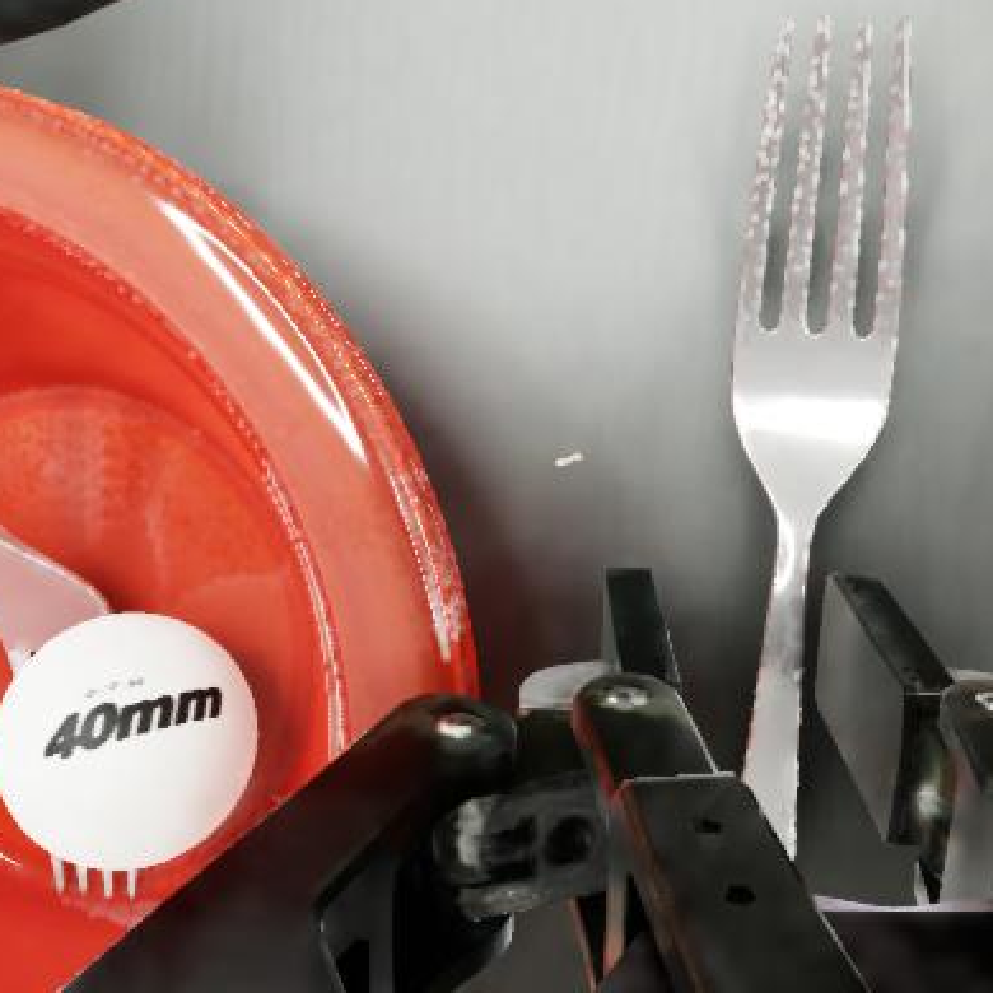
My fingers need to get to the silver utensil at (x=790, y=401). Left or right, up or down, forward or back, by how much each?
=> right by 1.0 cm, up by 3.2 cm, forward by 1.7 cm
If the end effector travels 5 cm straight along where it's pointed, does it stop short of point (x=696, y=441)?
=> no
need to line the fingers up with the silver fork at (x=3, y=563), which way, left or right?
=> left
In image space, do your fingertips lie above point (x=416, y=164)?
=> no
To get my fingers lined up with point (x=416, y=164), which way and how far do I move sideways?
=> left by 5.0 cm
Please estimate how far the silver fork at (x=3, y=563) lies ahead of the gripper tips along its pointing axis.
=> approximately 1.7 cm
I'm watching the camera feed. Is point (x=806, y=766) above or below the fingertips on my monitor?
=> below
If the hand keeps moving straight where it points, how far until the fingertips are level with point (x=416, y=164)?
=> approximately 4.4 cm
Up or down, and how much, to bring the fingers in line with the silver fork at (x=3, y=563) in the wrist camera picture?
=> up by 0.3 cm
